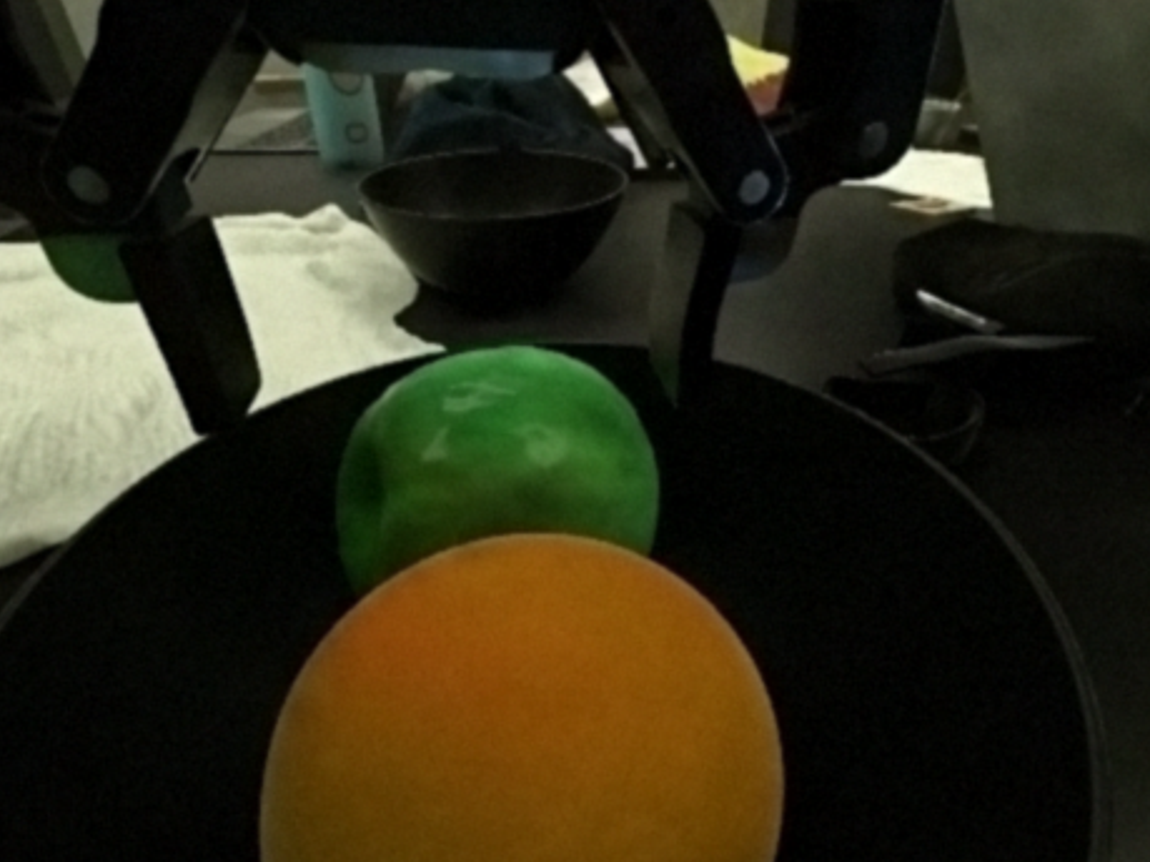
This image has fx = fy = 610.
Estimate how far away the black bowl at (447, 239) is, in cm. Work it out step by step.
Physical size: about 13.9 cm
Edges: (373, 224), (610, 224)
Size in the image = 610 - 373 = 237 px
Depth = focal length * physical size / size in the image = 610 * 13.9 / 237 = 35.8 cm
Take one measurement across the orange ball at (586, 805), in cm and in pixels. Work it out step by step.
Physical size: about 6.3 cm
Edges: (260, 805), (781, 805)
Size in the image = 781 - 260 = 521 px
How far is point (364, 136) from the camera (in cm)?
66.3
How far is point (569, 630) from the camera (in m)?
0.072
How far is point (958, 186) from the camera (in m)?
0.607
